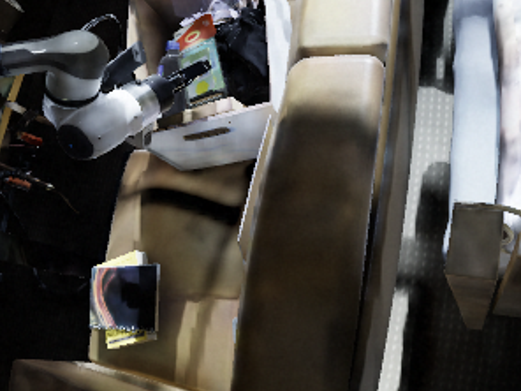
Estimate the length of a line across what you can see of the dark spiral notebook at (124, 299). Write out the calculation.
Real size ≈ 15.3 cm
Edge pixels: (124, 266), (124, 332)
Size in the image = 332 - 266 = 66 px
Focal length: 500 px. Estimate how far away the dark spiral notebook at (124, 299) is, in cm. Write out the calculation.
Distance from the camera = focal length * real size / size in the image = 500 * 15.3 / 66 = 115.9 cm
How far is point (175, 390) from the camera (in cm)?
113.0
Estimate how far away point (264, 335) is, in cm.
62.5
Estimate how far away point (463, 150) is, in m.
0.717
